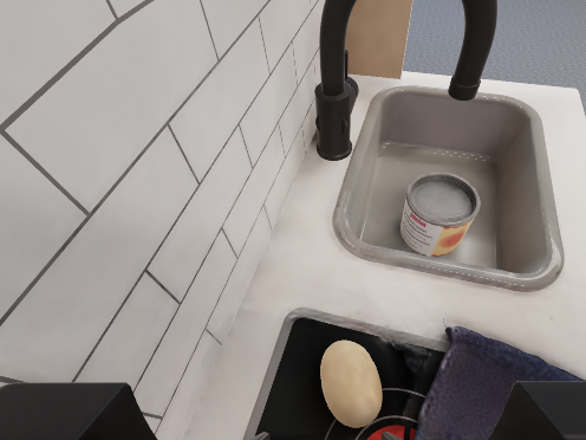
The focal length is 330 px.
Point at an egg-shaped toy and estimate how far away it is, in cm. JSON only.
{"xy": [358, 379], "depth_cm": 17.7}
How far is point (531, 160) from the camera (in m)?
0.315
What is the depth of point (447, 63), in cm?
156.6
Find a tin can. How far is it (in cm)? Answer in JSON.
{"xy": [441, 244], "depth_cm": 31.1}
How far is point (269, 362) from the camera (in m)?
0.215
